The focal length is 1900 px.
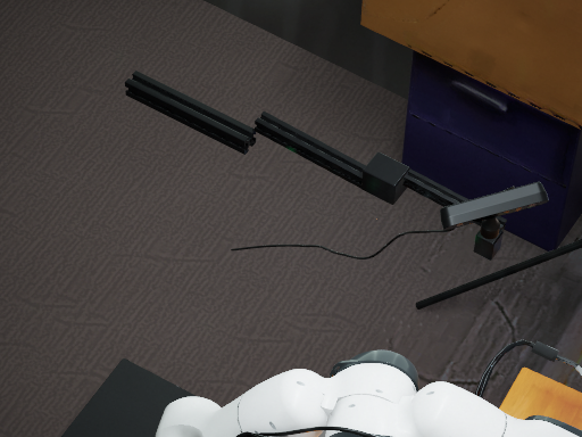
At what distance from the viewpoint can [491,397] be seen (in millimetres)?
4173

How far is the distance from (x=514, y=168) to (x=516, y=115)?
0.564 feet

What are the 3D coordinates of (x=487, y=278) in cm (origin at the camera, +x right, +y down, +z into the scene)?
(43.6, 13.3, 423.6)

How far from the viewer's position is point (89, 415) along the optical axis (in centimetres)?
324.5

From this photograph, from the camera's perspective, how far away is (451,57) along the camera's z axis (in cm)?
411.2

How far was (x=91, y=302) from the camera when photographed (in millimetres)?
4311

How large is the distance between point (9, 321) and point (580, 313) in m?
1.29

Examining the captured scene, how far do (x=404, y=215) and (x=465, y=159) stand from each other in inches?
8.77

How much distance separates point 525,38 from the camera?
3939 millimetres

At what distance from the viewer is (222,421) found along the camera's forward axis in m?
2.62

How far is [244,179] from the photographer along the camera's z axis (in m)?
4.54

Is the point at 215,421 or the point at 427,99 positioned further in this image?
the point at 427,99

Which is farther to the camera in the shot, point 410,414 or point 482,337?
point 482,337

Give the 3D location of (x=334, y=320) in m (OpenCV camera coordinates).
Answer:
(0.099, 0.229, 4.293)

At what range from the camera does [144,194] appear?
4.51 meters

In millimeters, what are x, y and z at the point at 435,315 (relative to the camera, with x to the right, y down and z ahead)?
(328, 220, 4307)

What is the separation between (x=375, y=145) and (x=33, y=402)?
1.07 metres

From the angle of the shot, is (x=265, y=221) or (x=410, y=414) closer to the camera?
(x=410, y=414)

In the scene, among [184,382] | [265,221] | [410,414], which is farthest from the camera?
[265,221]

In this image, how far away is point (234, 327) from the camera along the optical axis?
4.28 metres

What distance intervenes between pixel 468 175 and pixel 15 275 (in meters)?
1.07

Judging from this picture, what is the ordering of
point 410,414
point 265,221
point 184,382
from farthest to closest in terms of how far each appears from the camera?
point 265,221 → point 184,382 → point 410,414

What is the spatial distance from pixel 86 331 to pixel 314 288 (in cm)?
52.6
